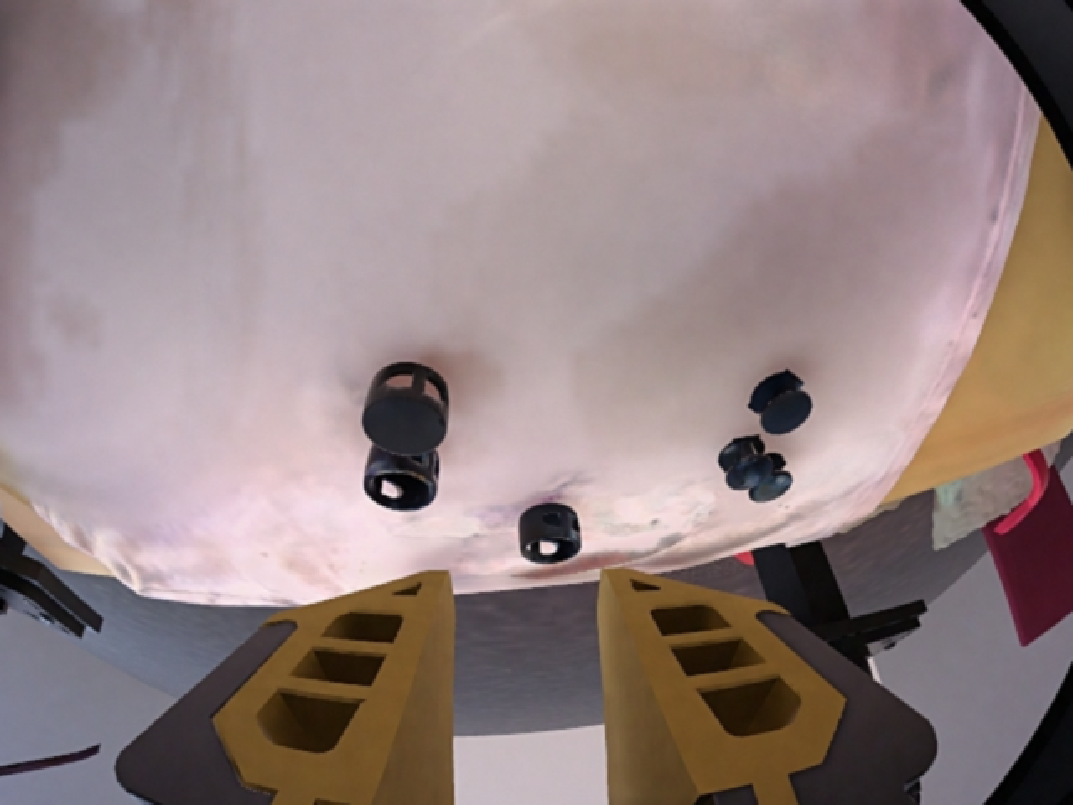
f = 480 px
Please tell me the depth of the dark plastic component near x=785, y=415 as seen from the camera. About 9 centimetres.
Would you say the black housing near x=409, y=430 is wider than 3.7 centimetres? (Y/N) N.
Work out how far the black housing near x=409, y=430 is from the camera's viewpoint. About 9 centimetres.
